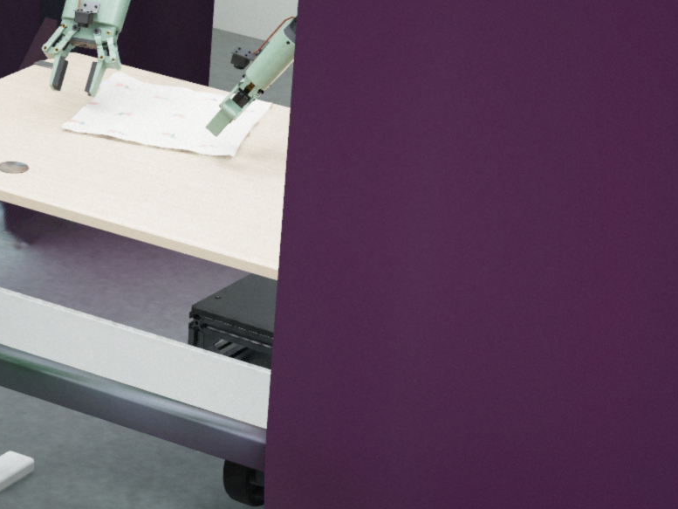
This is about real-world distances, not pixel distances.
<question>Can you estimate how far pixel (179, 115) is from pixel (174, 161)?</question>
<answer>0.2m</answer>
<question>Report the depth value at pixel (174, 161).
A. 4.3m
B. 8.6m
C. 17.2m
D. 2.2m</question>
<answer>A</answer>
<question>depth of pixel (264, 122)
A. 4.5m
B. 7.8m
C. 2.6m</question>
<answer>A</answer>
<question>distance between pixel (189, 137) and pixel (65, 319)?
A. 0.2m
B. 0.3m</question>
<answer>B</answer>
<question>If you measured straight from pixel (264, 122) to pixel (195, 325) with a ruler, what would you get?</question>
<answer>0.4m</answer>
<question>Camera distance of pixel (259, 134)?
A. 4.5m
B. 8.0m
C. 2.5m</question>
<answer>A</answer>
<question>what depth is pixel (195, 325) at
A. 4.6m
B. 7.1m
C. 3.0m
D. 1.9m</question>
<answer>A</answer>
